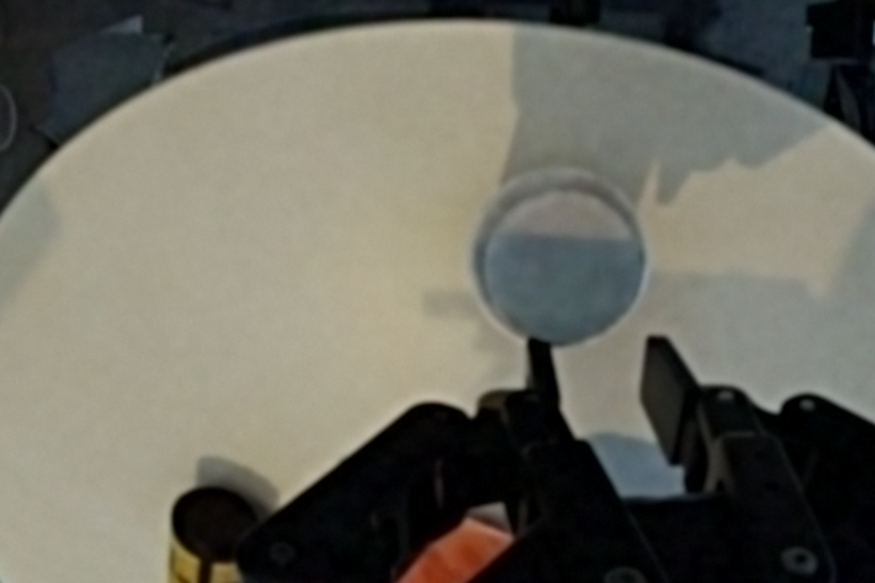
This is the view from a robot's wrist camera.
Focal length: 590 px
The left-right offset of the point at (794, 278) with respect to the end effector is four inches right.
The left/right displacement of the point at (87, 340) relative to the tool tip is ten inches left.
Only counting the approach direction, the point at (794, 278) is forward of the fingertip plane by three inches.
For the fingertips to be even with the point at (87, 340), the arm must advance four inches.
